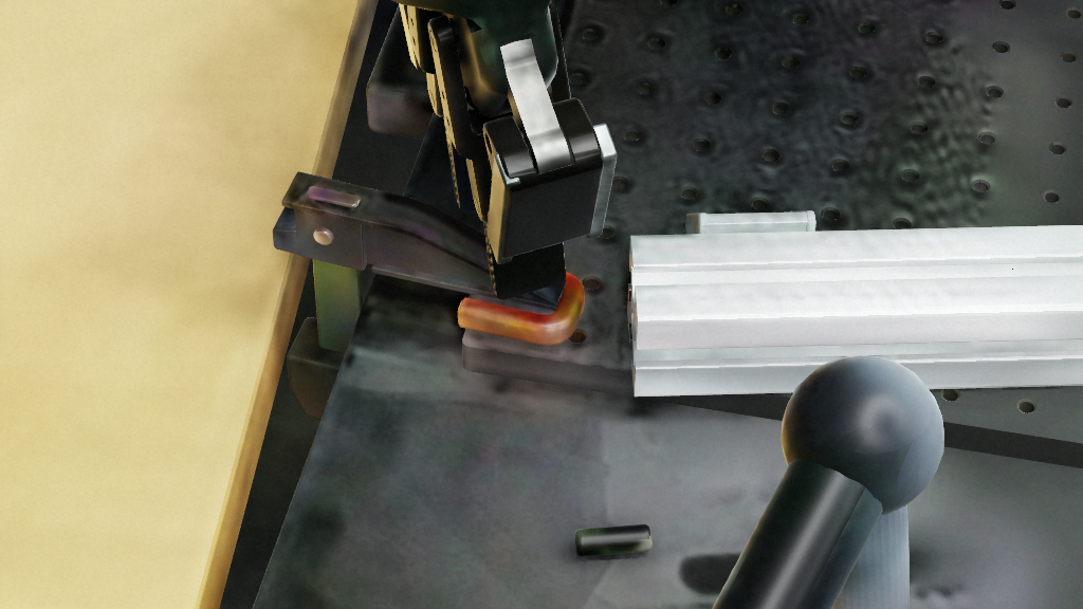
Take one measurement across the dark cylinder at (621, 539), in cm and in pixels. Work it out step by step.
Real size ≈ 2.5 cm
Edge pixels: (574, 543), (651, 537)
Size in the image = √((651 − 574)² + (543 − 537)²) = 77 px
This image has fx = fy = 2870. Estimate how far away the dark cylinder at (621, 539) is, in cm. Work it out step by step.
Depth = focal length × real size / size in the image = 2870 × 2.5 / 77 = 93.2 cm
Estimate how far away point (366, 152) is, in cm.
217.0
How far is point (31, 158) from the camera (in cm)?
107.4
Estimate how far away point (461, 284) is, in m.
0.977
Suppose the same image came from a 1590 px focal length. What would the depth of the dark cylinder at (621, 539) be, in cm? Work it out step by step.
Depth = focal length × real size / size in the image = 1590 × 2.5 / 77 = 51.6 cm
